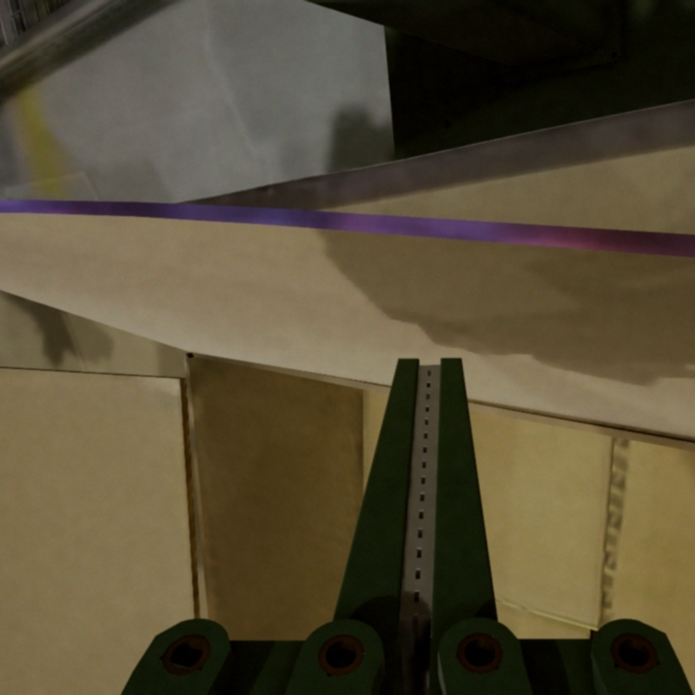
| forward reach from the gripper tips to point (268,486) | 0.190 m |
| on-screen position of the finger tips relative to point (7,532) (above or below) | above |
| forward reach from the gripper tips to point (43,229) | 0.023 m |
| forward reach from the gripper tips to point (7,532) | 0.147 m |
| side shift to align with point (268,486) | 0.105 m to the left |
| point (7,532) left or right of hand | left |
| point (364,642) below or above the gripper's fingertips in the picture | below |
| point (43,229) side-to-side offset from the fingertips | 0.089 m to the left |
